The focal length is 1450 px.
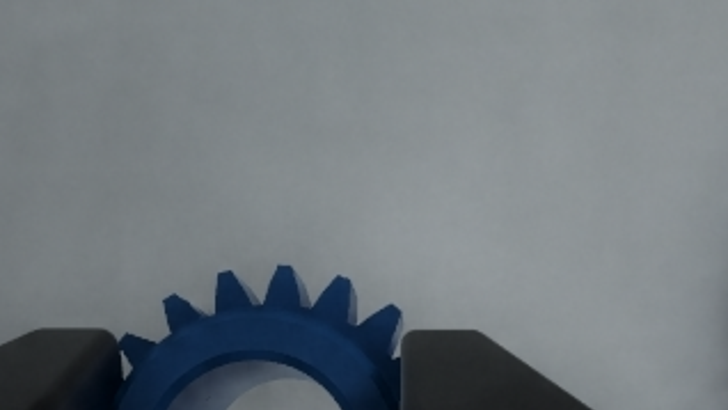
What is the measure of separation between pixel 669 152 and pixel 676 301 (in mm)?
12

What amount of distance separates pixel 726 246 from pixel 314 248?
1.31 inches

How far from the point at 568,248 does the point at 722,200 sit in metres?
0.013

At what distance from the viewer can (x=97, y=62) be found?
12.1 centimetres

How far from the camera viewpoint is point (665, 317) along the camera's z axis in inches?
4.56

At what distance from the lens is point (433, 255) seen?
0.385 ft

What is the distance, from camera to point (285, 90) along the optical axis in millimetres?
120

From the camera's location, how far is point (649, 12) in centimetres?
12.1

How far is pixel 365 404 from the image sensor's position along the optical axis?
0.234ft

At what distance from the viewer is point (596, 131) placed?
0.119 m

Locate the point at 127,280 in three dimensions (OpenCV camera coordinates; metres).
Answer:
(-0.019, 0.006, 0.117)

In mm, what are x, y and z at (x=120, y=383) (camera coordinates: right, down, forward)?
(-13, 9, 75)

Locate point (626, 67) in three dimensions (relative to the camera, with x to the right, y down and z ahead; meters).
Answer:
(0.022, -0.011, 0.120)

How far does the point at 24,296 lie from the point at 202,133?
0.019 meters

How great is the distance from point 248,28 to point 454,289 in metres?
0.028

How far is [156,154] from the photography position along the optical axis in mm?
119

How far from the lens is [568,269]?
0.117 m

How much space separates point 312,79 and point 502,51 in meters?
0.016
